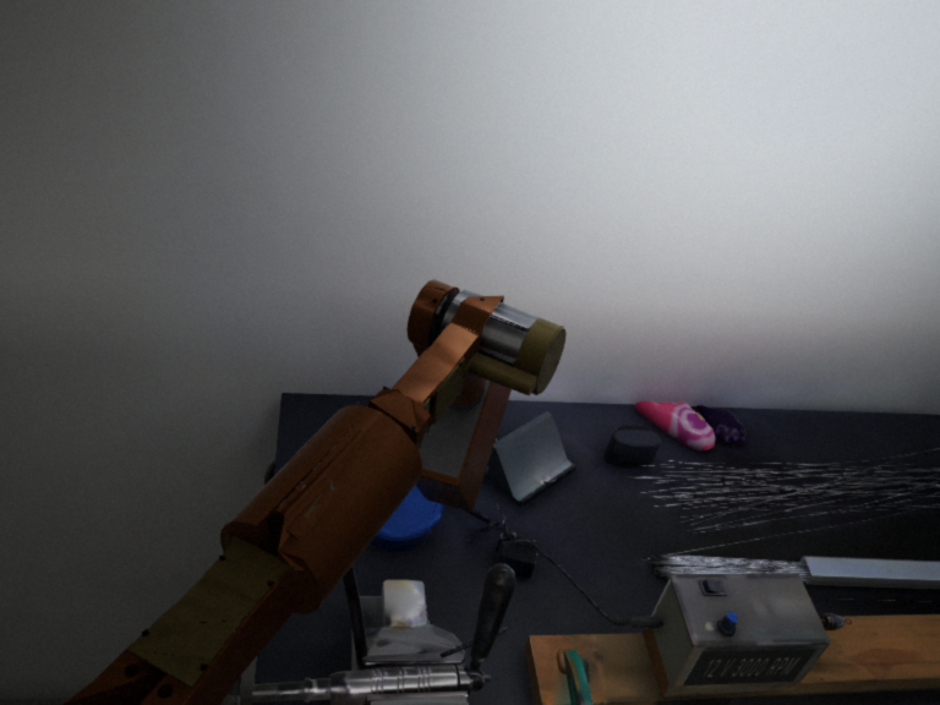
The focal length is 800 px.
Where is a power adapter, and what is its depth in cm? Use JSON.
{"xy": [526, 555], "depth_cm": 79.9}
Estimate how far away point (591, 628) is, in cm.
77.5
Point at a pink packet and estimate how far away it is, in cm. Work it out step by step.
Position in the image: (693, 431)
Edges: (652, 401), (714, 444)
Size in pixels = √((714 − 652)² + (444 − 401)²) = 75 px
True size ≈ 9.0 cm
Depth = focal length × true size ÷ size in pixels = 800 × 9.0 ÷ 75 = 96.0 cm
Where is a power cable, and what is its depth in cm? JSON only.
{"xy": [654, 622], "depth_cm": 70.1}
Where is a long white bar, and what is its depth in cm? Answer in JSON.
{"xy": [916, 572], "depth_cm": 86.8}
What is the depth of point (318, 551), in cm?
36.8
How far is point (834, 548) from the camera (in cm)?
89.9
